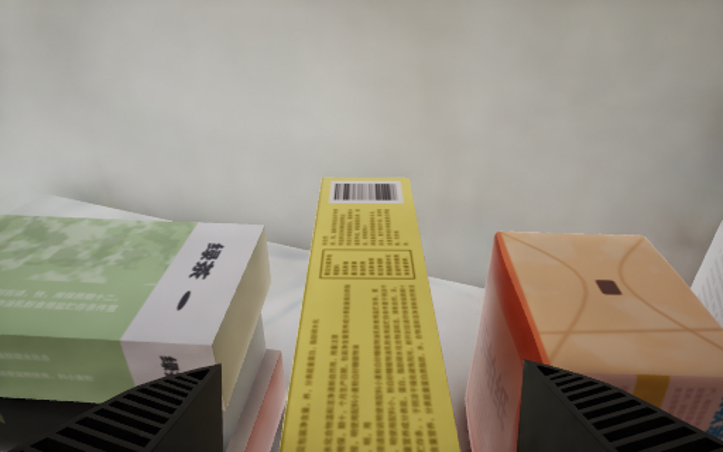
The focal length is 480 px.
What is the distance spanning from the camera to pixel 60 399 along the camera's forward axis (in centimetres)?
16.9

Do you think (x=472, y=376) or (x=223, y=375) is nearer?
(x=223, y=375)

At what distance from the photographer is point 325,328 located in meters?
0.145

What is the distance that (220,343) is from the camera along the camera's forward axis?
0.519 ft

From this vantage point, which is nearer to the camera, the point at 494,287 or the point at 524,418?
the point at 524,418

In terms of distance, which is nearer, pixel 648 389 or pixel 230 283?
pixel 648 389

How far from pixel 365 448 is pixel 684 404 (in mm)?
99

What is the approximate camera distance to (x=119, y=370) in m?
0.159

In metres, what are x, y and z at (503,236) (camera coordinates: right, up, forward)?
(0.058, -0.004, 0.199)

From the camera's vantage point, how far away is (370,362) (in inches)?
5.26

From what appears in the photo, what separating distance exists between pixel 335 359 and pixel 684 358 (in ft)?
0.339

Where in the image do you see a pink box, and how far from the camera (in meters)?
[267, 383], 0.224 meters

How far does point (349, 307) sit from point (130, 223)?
0.376 ft

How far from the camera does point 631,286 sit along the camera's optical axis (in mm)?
172

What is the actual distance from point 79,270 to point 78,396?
0.045m

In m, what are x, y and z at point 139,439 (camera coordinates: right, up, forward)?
(-0.038, -0.036, 0.083)

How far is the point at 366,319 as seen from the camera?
148 mm

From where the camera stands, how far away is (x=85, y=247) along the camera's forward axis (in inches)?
7.64

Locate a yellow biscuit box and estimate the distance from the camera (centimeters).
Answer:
[350,298], 15.6 centimeters
